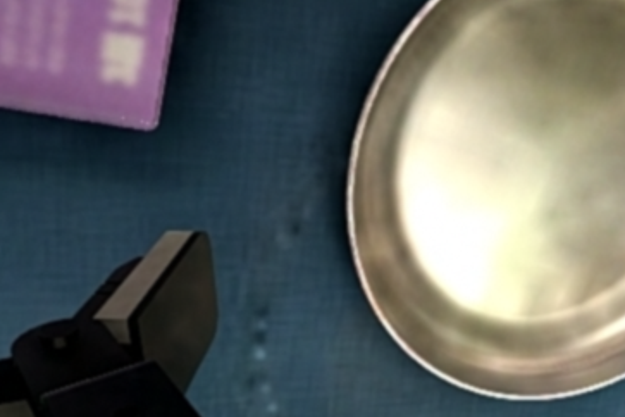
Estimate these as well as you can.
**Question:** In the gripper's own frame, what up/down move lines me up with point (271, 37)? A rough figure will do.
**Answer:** 4 centimetres up

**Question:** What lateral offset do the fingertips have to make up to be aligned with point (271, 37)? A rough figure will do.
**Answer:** 4 centimetres left

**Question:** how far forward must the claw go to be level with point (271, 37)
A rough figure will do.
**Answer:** 6 centimetres

